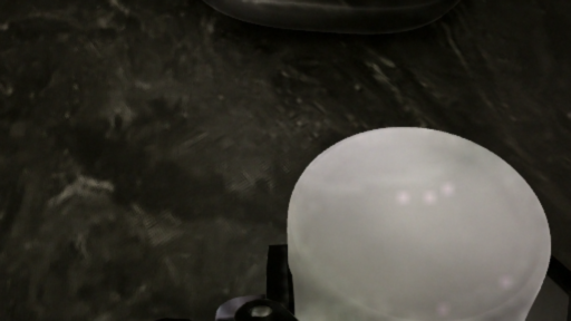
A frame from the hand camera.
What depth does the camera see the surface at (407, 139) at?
14.9 cm.

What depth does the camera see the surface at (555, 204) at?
26.2 cm.

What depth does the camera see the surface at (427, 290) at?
11.8 cm.

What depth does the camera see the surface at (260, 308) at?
11.6 cm.

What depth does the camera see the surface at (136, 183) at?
25.3 cm.

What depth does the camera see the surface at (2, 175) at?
25.0 cm.

